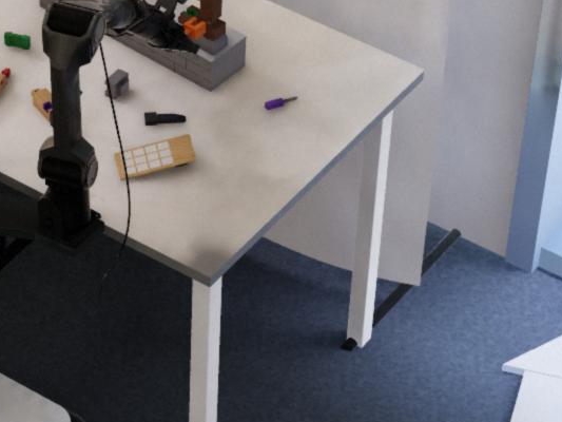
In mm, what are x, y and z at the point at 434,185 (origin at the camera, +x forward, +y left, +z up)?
(5447, -352, 59)

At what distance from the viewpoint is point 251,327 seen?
17.206 ft

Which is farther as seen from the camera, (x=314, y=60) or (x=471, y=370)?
(x=471, y=370)

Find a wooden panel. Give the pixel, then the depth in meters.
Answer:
(143, 164), 4.472 meters

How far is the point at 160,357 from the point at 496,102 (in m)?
0.916

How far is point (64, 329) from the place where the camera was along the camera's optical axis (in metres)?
5.214

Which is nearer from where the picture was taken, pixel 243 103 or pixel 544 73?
pixel 243 103

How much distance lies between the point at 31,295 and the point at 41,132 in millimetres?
818

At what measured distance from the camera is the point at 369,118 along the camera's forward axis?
4.623 m

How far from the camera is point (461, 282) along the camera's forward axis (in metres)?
5.381

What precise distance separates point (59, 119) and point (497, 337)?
4.801 ft

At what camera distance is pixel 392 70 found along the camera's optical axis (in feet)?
15.543

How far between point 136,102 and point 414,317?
0.987 meters

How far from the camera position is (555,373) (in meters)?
5.151

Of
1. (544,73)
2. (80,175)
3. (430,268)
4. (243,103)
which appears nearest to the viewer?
(80,175)

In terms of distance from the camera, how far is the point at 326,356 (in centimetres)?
518.9

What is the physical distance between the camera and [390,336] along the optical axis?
206.44 inches

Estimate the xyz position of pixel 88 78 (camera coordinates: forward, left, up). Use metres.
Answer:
(4.677, 0.380, 0.260)
